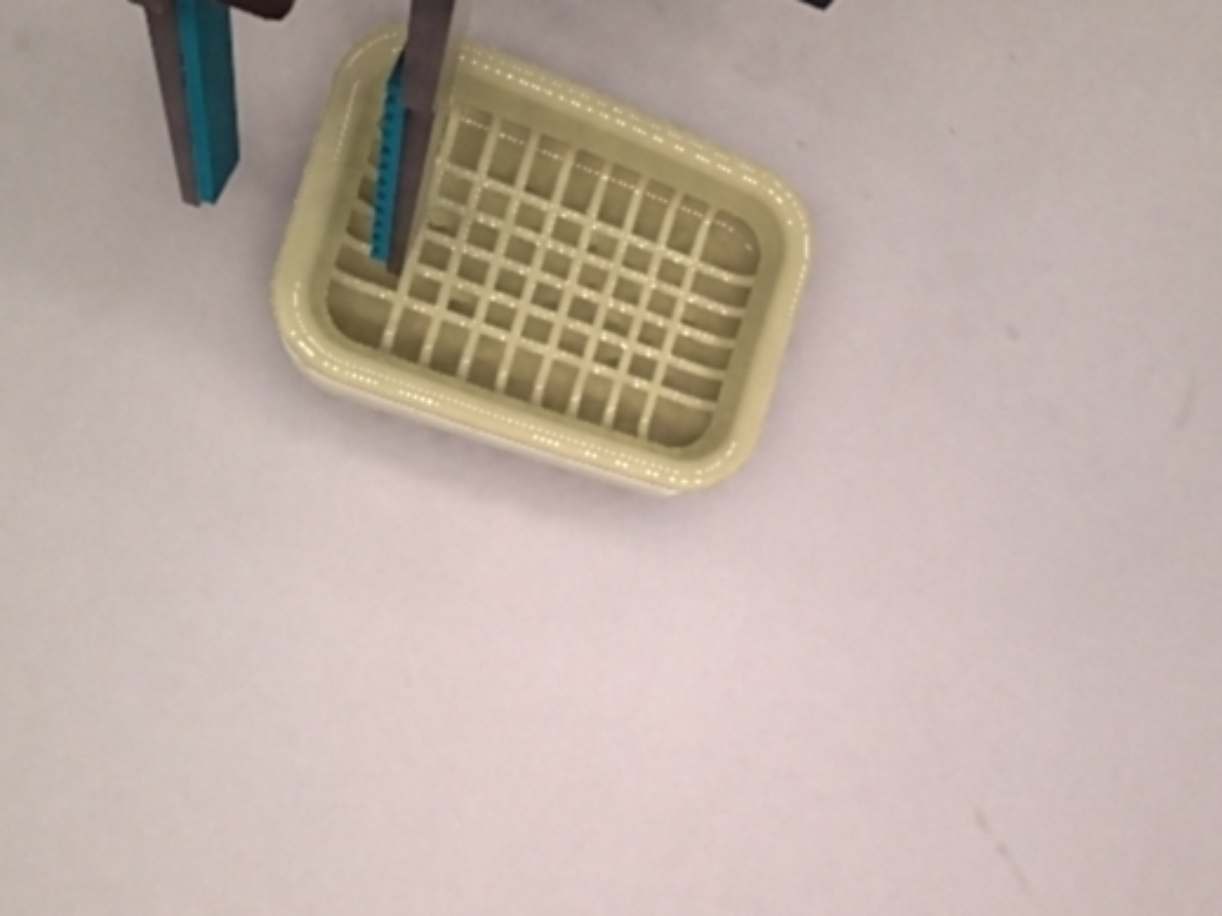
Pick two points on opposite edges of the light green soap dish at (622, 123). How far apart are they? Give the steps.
True size ≈ 12.1 cm
Opposite edges: (301, 184), (788, 340)
Apparent size = √((788 - 301)² + (340 - 184)²) = 511 px
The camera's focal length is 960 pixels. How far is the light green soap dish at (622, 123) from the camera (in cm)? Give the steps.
Depth = focal length · true size / apparent size = 960 · 12.1 / 511 = 22.7 cm
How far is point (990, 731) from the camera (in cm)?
30.8
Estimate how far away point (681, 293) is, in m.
0.26
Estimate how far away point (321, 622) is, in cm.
25.5
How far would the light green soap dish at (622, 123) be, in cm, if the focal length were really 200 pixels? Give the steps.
Depth = focal length · true size / apparent size = 200 · 12.1 / 511 = 4.7 cm
